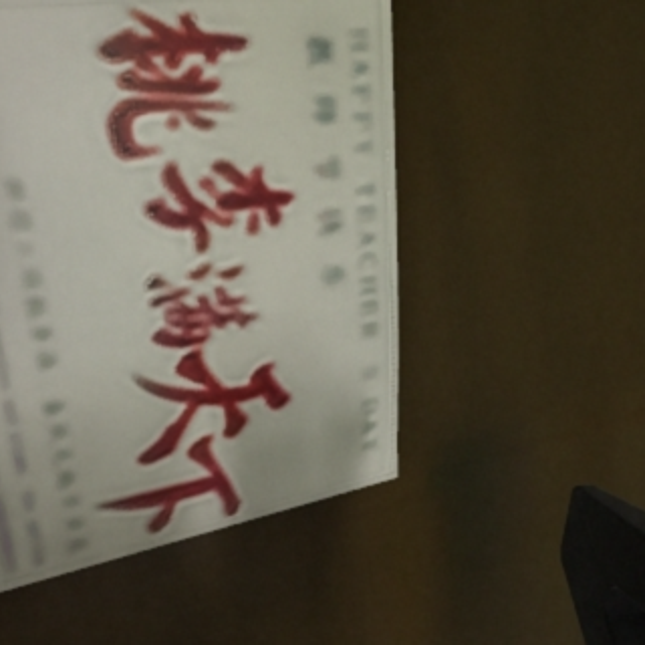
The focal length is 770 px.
Taken left-right from the claw, pixel column 117, row 454 is located 29 millimetres left.
Straight-line range from the fingertips to pixel column 379, row 416: 62 millimetres.
The forward distance from the fingertips along the approach axis to pixel column 117, row 454 is 34 millimetres.
